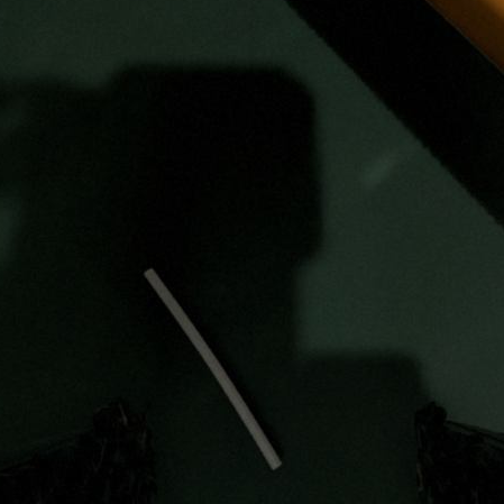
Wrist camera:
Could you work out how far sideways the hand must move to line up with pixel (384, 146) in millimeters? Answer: Probably 21 millimeters right.
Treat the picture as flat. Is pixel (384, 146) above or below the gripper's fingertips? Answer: In the picture, pixel (384, 146) is above the gripper's fingertips.
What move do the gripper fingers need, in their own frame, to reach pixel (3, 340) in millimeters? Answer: That's 50 millimeters left, 10 millimeters up and 22 millimeters forward.
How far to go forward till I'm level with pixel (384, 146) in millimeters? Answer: I'd say 49 millimeters.
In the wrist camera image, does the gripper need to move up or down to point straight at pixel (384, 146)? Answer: Up, as the camera sees it.
